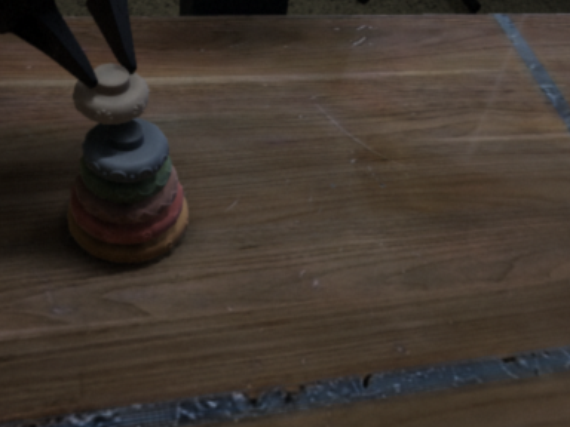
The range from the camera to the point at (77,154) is 66.1 cm.
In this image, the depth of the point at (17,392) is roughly 50.6 cm.
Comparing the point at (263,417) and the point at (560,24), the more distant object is the point at (560,24).
